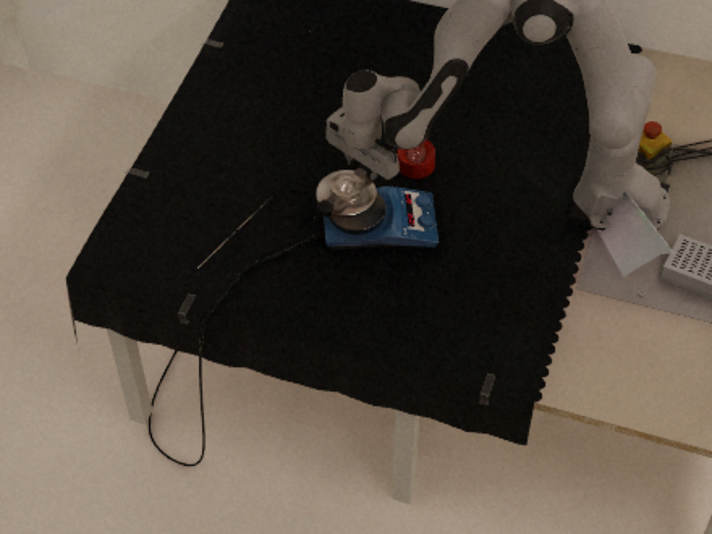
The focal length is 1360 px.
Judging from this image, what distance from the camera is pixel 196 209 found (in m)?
3.343

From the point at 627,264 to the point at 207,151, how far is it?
1.084 metres

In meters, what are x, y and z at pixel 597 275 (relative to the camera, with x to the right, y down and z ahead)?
(0.564, 0.020, 3.206)

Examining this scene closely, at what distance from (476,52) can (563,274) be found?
60.1cm

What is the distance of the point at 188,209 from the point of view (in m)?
3.343

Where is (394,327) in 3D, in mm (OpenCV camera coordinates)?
(87, 139, 3120)

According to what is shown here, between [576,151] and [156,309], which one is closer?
[156,309]

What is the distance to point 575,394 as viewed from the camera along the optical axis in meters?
3.009

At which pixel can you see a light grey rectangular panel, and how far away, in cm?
[627, 237], 319.9 cm

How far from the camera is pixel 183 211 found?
3.340 m

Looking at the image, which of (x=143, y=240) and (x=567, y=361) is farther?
(x=143, y=240)

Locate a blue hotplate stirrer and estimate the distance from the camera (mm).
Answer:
(410, 217), 3257 mm

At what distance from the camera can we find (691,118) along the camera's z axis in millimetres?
3518

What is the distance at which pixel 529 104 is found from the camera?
3556mm

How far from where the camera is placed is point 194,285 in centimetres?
319.7

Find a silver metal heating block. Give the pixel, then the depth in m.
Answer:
(356,186), 3.226 m

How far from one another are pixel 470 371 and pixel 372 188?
0.516m

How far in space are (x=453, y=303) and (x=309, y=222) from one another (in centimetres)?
41.9

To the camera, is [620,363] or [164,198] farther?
[164,198]

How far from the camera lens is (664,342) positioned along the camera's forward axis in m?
3.093
